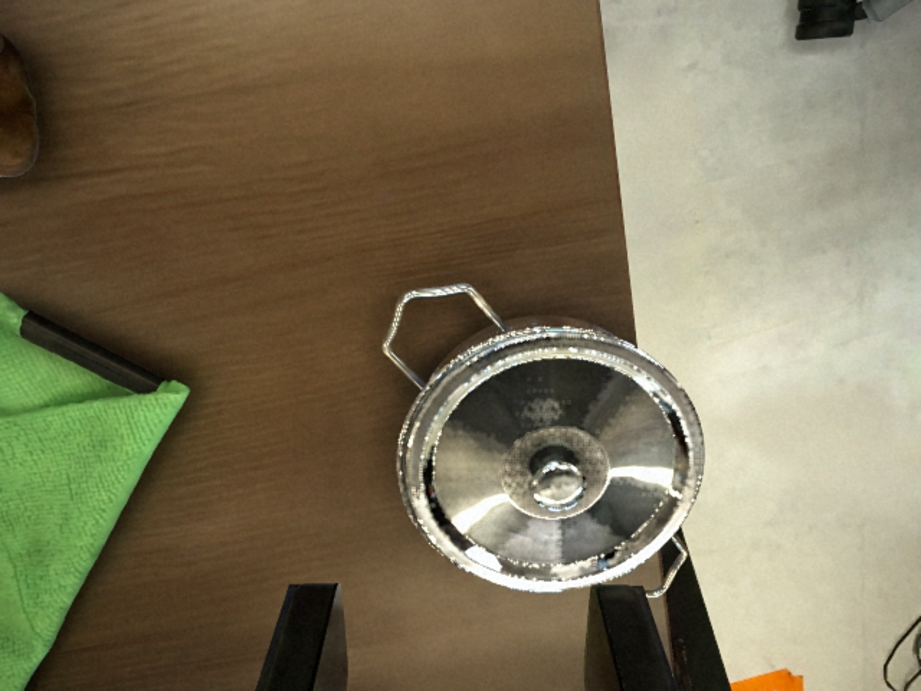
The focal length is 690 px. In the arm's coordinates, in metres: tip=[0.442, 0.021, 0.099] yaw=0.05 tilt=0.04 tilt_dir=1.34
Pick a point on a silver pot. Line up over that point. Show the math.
Silver pot: at (550, 321)
Where the gripper would land: (458, 319)
Gap right in the picture ≈ 0.030 m
Gap up in the picture ≈ 0.003 m
Picture right, in the arm's axes = (cos(yaw), sin(yaw)) = (cos(0.05), sin(0.05)) = (0.999, 0.050)
Picture up, in the arm's axes = (-sin(yaw), cos(yaw)) = (-0.050, 0.999)
Move = gap right × picture right + gap up × picture up = 0.030 × (0.999, 0.050) + 0.003 × (-0.050, 0.999) = (0.030, 0.004) m
Target = tip + move = (0.442, 0.021) + (0.030, 0.004) = (0.472, 0.025) m
Distance to move = √(0.030² + 0.004²) = 0.030 m
Lined up before moving (within 0.02 m)? 0.030 ≥ 0.02, so no
